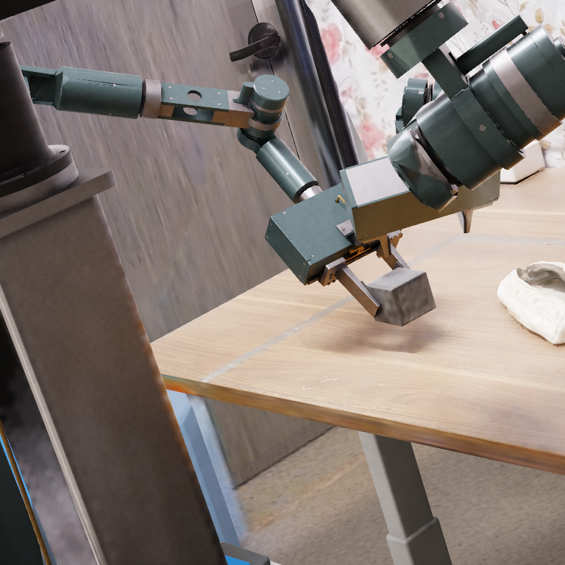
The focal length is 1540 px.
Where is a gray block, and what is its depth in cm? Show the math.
Pixel: (410, 290)
Endpoints: (381, 302), (431, 288)
Apparent size = √((431 - 381)² + (302 - 288)²) = 52 px
True size ≈ 6.2 cm
Distance = focal length · true size / apparent size = 1540 · 6.2 / 52 = 183.6 cm
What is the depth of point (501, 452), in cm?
154.2
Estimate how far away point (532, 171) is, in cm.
237.4
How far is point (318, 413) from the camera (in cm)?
176.4
